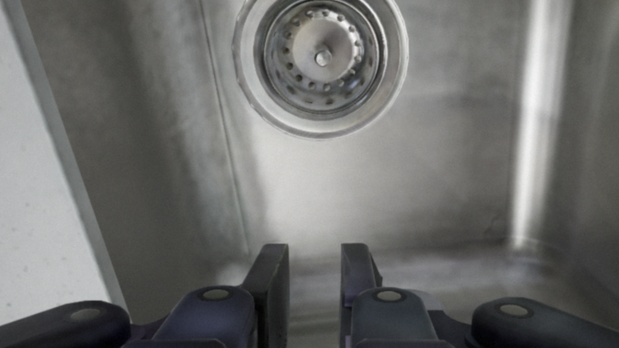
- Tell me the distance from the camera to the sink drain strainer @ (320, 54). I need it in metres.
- 0.328 m
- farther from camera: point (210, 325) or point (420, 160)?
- point (420, 160)
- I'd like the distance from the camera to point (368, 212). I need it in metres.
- 0.366 m
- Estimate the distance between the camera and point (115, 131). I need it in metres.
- 0.255 m
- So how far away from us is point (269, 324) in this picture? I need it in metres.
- 0.086 m
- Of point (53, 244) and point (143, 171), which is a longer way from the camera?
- point (143, 171)
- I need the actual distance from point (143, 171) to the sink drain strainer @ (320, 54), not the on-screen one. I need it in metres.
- 0.141 m
